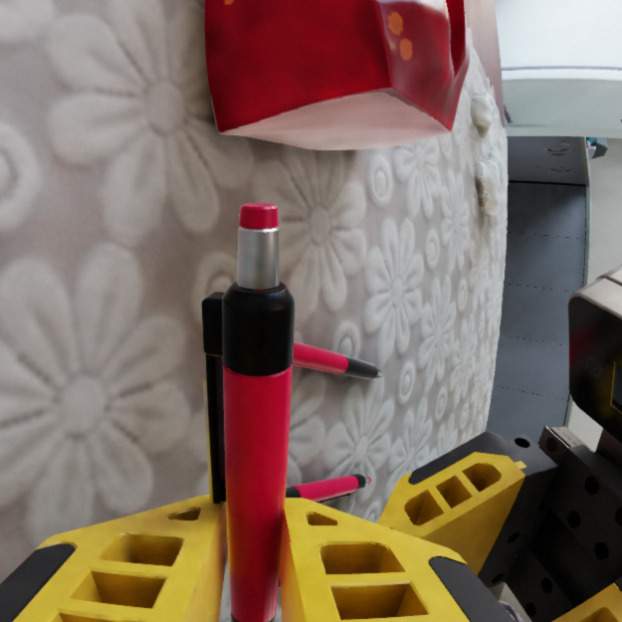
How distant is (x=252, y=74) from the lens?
0.158 m

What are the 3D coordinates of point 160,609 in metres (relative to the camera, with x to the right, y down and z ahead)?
(-0.017, 0.034, 0.046)

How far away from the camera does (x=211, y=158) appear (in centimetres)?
16.6

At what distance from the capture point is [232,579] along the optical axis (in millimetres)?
85

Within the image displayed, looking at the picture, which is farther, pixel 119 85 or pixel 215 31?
pixel 215 31

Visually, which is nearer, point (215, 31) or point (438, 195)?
point (215, 31)

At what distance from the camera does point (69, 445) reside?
125 millimetres

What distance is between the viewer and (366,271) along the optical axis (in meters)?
0.270

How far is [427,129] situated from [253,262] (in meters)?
0.141

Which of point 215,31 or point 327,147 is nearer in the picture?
point 215,31

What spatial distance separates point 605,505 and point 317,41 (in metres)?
0.169

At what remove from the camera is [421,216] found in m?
0.336

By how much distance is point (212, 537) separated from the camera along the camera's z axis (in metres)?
0.068

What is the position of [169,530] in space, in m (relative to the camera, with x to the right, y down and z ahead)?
(-0.022, 0.034, 0.067)

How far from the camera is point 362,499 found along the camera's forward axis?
300mm

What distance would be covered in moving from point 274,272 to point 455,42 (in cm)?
14.7

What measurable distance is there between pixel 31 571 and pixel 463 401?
482mm

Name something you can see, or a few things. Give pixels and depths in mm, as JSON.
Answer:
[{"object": "red click pen", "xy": [325, 493], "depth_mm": 238}]
